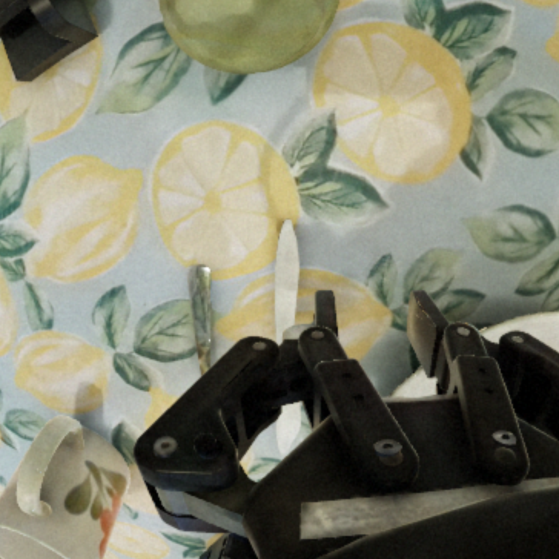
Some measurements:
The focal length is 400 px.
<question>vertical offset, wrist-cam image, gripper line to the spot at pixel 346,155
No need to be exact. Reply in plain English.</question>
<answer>The up/down offset of the spot at pixel 346,155 from the tool axis, in the end effector's frame, is 6 cm up.</answer>
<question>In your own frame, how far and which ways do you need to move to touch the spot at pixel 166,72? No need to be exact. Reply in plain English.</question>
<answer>Along the gripper's own axes, the spot at pixel 166,72 is offset from the fingertips by 9 cm left, 11 cm up and 4 cm forward.</answer>
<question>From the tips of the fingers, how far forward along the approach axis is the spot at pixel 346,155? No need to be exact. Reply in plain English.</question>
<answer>Depth-wise, along the approach, the spot at pixel 346,155 lies in front of the fingers by 4 cm.</answer>
